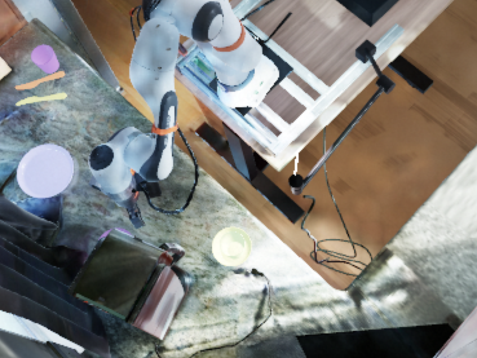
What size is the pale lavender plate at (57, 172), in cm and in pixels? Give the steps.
Actual span ≈ 18.3 cm
Edge pixels: (16, 171), (73, 171)
Apparent span = 73 - 16 = 57 px
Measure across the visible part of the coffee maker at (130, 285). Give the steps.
Actual span ≈ 20.0 cm
Edge pixels: (115, 316), (151, 244)
Apparent span = √((151 - 115)² + (316 - 244)²) = 80 px
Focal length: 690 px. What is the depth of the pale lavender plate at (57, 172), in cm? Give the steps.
Depth = focal length × actual span / apparent span = 690 × 18.3 / 57 = 221.5 cm
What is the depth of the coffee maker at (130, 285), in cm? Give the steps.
Depth = focal length × actual span / apparent span = 690 × 20.0 / 80 = 172.5 cm
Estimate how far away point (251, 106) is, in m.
2.365
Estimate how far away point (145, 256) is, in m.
1.770
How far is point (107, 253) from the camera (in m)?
1.776
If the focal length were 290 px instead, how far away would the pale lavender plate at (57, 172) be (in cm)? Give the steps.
Depth = focal length × actual span / apparent span = 290 × 18.3 / 57 = 93.1 cm
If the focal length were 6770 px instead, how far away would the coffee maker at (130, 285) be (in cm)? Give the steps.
Depth = focal length × actual span / apparent span = 6770 × 20.0 / 80 = 1692.5 cm
